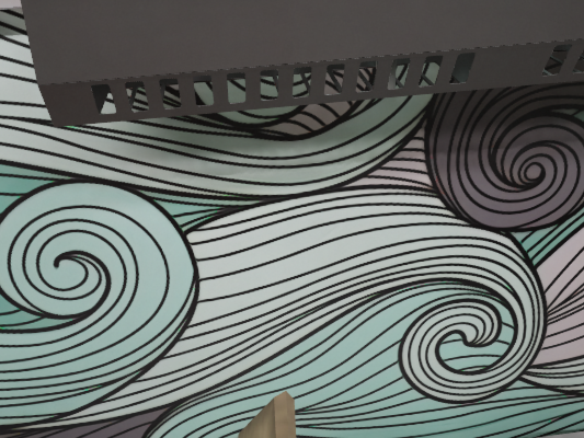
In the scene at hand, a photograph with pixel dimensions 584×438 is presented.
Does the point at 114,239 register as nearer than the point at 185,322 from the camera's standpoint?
Yes

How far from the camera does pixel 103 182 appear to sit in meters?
0.46

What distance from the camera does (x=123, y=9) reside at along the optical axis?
0.892ft

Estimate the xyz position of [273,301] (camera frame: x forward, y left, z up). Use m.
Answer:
(0.516, 0.014, -0.060)

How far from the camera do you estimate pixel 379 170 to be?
479mm

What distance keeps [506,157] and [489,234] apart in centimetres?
6.0

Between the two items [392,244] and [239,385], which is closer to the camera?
[392,244]

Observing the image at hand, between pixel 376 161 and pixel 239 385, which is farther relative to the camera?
pixel 239 385

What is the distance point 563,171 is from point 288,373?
251 millimetres

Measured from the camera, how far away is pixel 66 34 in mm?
274

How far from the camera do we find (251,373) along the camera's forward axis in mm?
542

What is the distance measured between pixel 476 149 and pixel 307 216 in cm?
12.3

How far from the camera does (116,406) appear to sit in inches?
21.33

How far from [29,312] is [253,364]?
16.7 cm

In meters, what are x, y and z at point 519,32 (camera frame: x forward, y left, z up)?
(0.291, -0.094, 0.077)

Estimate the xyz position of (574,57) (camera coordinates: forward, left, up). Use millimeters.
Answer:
(304, -121, 69)

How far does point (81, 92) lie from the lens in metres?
0.29

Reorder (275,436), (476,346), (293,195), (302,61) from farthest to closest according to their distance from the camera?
(476,346)
(293,195)
(302,61)
(275,436)

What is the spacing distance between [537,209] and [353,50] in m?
0.27

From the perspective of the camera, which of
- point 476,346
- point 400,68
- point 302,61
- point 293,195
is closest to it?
point 302,61

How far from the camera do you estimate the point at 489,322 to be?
54.4cm

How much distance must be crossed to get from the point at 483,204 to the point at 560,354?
157 mm

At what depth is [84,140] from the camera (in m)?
0.45
